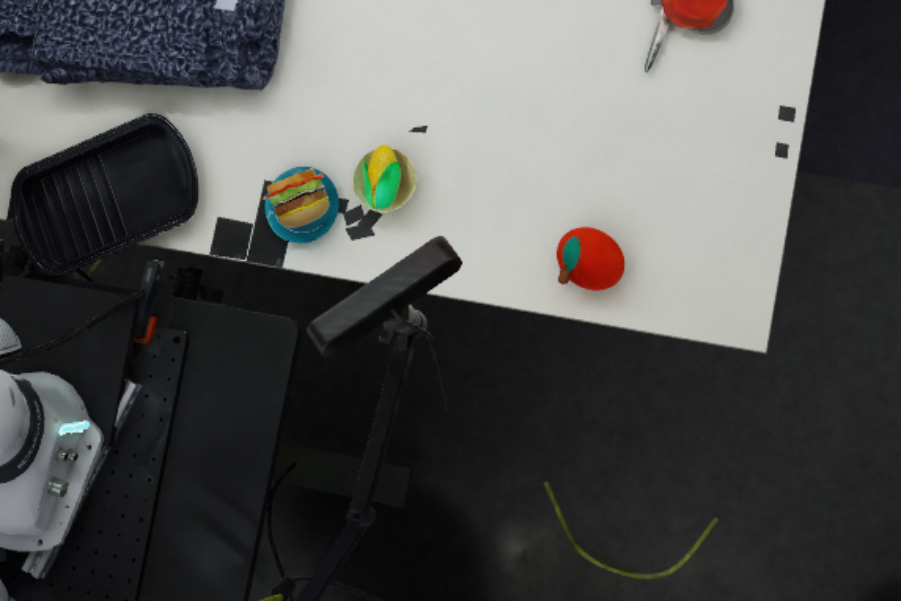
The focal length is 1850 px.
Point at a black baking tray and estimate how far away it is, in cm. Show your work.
Position in the image: (104, 216)
Edge pixels: (15, 232), (193, 156)
Size in the image = √((193 - 15)² + (232 - 156)²) = 194 px
Real size ≈ 26.0 cm
Distance from the camera = focal length · real size / size in the image = 1850 · 26.0 / 194 = 247.9 cm
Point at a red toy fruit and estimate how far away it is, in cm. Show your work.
Position in the image: (577, 254)
Edge pixels: (557, 258), (623, 258)
Size in the image = 623 - 557 = 66 px
Real size ≈ 8.1 cm
Distance from the camera = focal length · real size / size in the image = 1850 · 8.1 / 66 = 227.0 cm
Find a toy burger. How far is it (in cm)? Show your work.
Position in the image: (291, 197)
Edge pixels: (273, 209), (325, 190)
Size in the image = √((325 - 273)² + (209 - 190)²) = 55 px
Real size ≈ 6.8 cm
Distance from the camera = focal length · real size / size in the image = 1850 · 6.8 / 55 = 228.7 cm
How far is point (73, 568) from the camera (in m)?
2.338
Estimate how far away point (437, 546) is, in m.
3.057
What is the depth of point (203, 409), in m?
2.340
